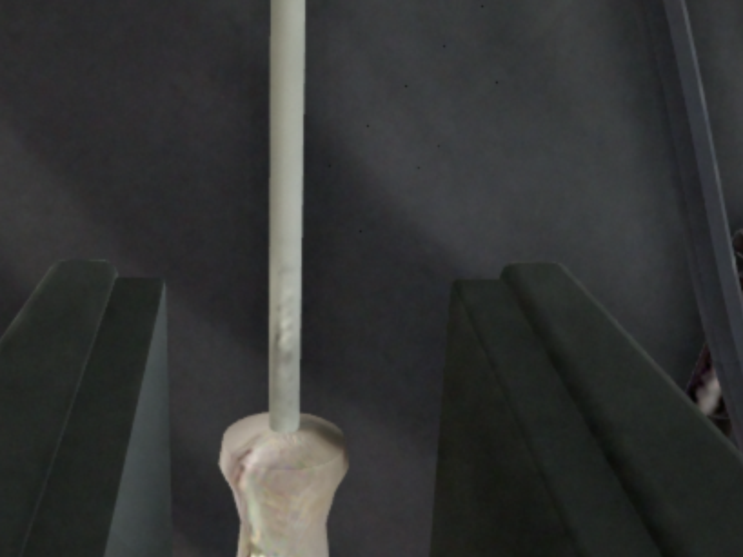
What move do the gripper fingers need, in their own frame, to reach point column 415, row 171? right by 12 millimetres, up by 6 millimetres, forward by 44 millimetres
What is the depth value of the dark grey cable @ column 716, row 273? 104 millimetres
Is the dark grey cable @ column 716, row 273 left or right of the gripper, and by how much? right by 39 millimetres
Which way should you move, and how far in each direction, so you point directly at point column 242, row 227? left by 5 millimetres, up by 1 millimetre
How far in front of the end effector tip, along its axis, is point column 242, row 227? 42 millimetres
